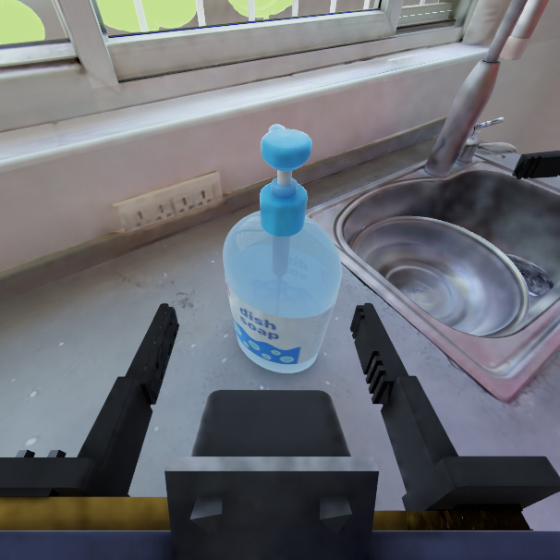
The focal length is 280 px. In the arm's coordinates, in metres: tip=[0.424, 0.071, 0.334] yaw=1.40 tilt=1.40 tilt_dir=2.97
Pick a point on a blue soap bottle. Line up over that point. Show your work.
Blue soap bottle: at (267, 244)
Spot straight below the gripper: (266, 436)
Error right in the picture ≈ 0.001 m
Error up in the picture ≈ 0.087 m
Picture right, in the arm's axes = (cos(yaw), sin(yaw)) = (cos(1.40), sin(1.40)) = (0.170, 0.985)
Picture up, in the arm's axes = (-sin(yaw), cos(yaw)) = (-0.985, 0.170)
Move = error right · picture right + error up · picture up = 0.001 · (0.170, 0.985) + 0.087 · (-0.985, 0.170) = (-0.086, 0.016) m
Goal = tip + move = (0.424, 0.071) + (-0.086, 0.016) = (0.338, 0.087) m
Distance to move = √((-0.086)² + 0.016²) = 0.087 m
Lined up before moving (within 0.02 m)? 0.087 ≥ 0.02, so no
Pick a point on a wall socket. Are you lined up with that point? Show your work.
Wall socket: at (155, 212)
Spot straight below the gripper: (266, 436)
Error right in the picture ≈ -0.187 m
Error up in the picture ≈ 0.323 m
Picture right, in the arm's axes = (cos(yaw), sin(yaw)) = (cos(1.40), sin(1.40)) = (0.170, 0.985)
Picture up, in the arm's axes = (-sin(yaw), cos(yaw)) = (-0.985, 0.170)
Move = error right · picture right + error up · picture up = -0.187 · (0.170, 0.985) + 0.323 · (-0.985, 0.170) = (-0.350, -0.129) m
Goal = tip + move = (0.424, 0.071) + (-0.350, -0.129) = (0.074, -0.058) m
Distance to move = √((-0.350)² + (-0.129)²) = 0.373 m
Lined up (within 0.02 m)? 0.373 ≥ 0.02, so no
